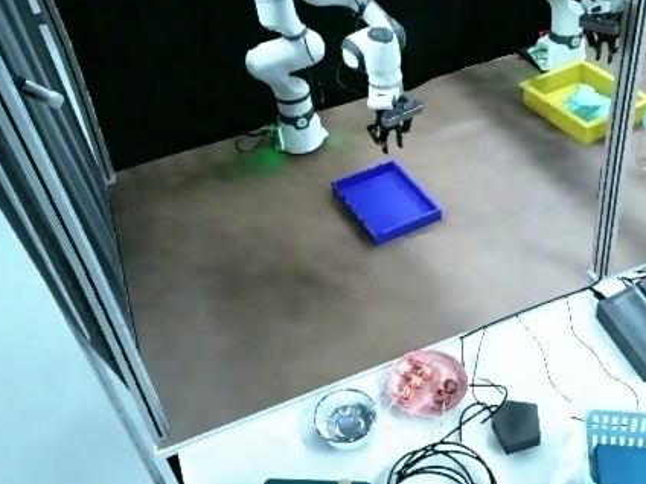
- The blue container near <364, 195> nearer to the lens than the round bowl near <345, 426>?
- No
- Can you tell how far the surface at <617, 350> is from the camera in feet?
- 5.7 feet
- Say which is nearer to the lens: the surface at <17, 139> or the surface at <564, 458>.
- The surface at <17, 139>
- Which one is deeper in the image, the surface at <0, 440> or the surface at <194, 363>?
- The surface at <0, 440>
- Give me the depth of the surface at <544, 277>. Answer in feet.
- 6.3 feet
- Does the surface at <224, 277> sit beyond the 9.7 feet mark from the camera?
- No
